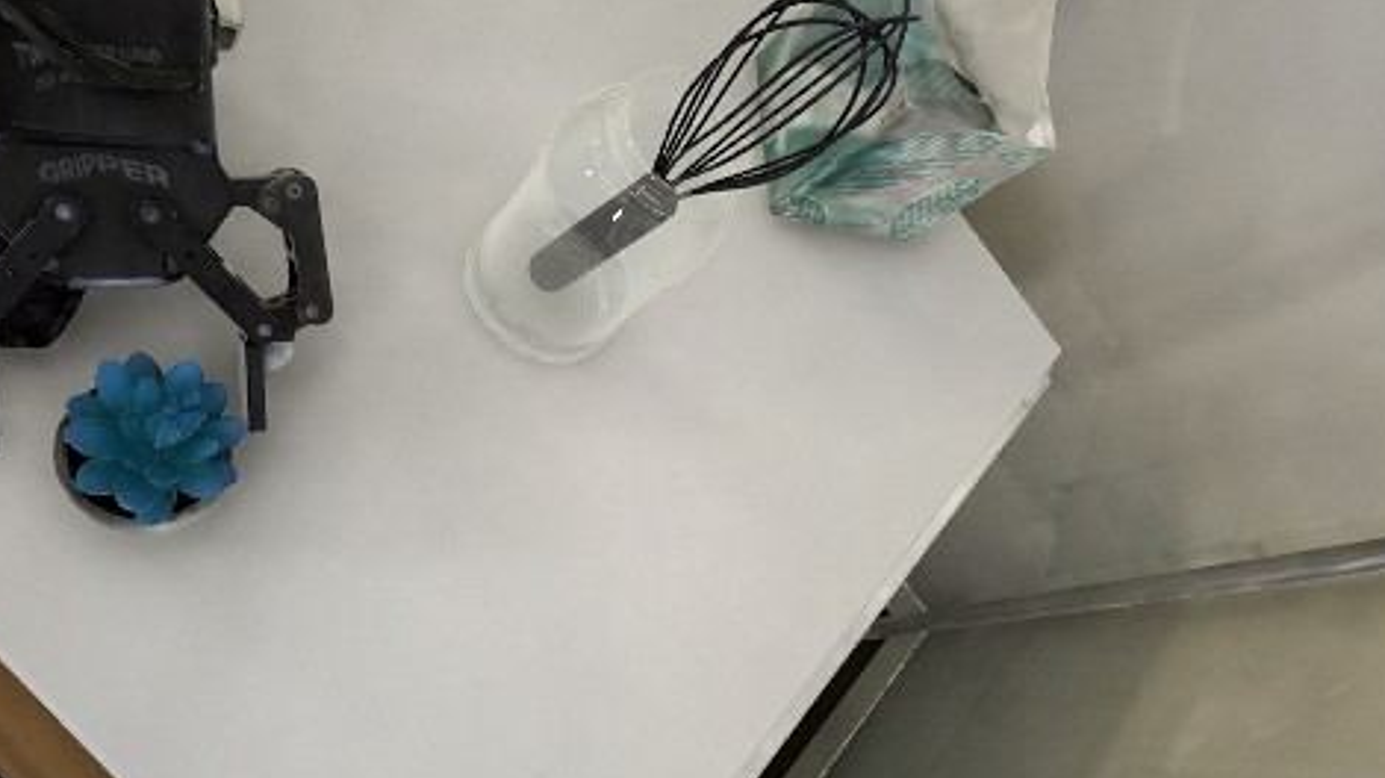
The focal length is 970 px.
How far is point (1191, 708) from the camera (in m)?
0.899
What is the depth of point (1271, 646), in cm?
89.8
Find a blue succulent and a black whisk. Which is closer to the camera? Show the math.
Blue succulent: pixel (166, 458), depth ≈ 36.2 cm
Black whisk: pixel (847, 25), depth ≈ 28.6 cm
Compare the depths: 28.6 < 36.2
Closer: black whisk
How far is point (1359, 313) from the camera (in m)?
0.751
